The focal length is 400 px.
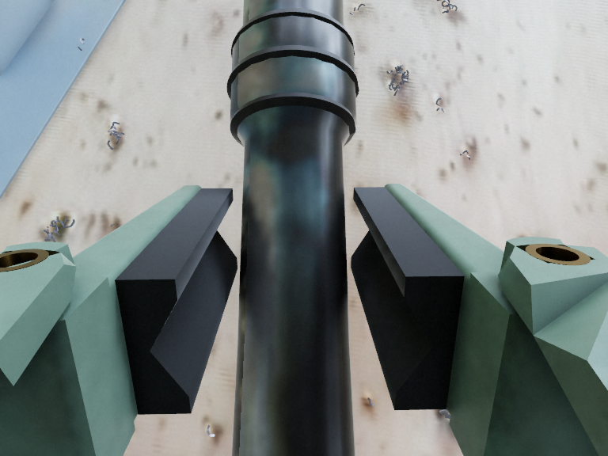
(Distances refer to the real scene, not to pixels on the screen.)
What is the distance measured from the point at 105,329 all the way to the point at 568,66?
0.646ft

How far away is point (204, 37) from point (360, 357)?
0.477ft

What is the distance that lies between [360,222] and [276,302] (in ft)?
0.238

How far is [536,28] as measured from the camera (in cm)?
17.6

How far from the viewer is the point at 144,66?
6.69 inches

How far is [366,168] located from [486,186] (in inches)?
1.75

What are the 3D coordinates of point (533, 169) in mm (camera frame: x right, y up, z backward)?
(86, 22, -152)

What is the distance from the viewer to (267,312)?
8.0 cm

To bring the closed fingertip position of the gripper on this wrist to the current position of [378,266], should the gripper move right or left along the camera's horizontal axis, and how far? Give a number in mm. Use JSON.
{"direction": "right", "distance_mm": 18}

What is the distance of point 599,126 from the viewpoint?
15.9 cm

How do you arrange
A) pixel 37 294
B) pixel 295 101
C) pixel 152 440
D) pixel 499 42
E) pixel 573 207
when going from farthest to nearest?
pixel 499 42 > pixel 573 207 > pixel 152 440 > pixel 295 101 > pixel 37 294

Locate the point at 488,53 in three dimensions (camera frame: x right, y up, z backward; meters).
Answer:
(0.078, 0.074, -0.172)

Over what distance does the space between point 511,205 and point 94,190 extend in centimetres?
15.3

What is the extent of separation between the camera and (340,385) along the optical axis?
0.078 m

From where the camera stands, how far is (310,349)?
7.7 cm

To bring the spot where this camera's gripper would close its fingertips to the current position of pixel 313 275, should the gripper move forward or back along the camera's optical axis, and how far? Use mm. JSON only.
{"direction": "back", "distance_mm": 19}

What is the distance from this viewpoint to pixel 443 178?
151mm

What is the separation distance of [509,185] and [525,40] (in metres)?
0.071

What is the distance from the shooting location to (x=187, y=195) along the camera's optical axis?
88 mm

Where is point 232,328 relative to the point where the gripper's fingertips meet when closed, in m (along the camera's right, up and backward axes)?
(-0.021, -0.033, -0.032)

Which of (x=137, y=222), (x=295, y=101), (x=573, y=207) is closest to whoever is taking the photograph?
(x=137, y=222)

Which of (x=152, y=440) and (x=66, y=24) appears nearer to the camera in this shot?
(x=152, y=440)

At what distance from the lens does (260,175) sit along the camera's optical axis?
0.298 ft

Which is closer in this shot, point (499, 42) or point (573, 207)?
point (573, 207)

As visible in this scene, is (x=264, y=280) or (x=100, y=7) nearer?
(x=264, y=280)

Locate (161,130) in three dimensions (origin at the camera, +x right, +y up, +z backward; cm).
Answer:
(-5.6, 3.8, -15.9)

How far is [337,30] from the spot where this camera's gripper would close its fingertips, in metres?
0.052
